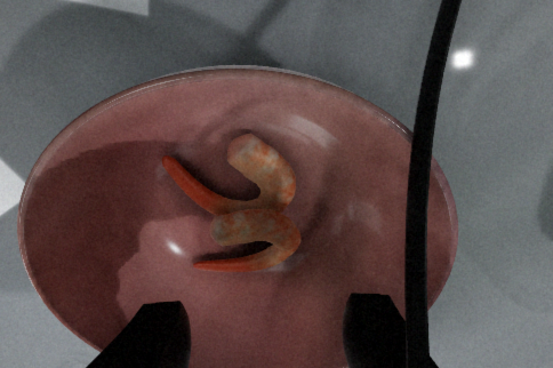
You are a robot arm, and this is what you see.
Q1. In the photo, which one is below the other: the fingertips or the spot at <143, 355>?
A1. The spot at <143, 355>.

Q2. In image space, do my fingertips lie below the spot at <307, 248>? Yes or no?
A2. Yes.

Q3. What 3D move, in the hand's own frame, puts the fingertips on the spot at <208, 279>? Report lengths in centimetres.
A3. 2.8 centimetres to the left, 2.7 centimetres down, 4.4 centimetres forward.

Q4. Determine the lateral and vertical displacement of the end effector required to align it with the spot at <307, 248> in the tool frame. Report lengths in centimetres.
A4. 2.1 centimetres to the right, 1.1 centimetres down.

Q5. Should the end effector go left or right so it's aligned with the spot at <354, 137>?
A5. Right.

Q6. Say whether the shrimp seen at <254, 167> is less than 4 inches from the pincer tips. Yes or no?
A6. Yes.

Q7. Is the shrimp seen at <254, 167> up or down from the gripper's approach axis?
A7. Up.

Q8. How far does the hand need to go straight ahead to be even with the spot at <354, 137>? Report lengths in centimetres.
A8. 3.2 centimetres.

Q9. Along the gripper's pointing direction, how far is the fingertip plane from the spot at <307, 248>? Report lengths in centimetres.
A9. 4.9 centimetres.

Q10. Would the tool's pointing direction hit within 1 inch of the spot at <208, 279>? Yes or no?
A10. No.

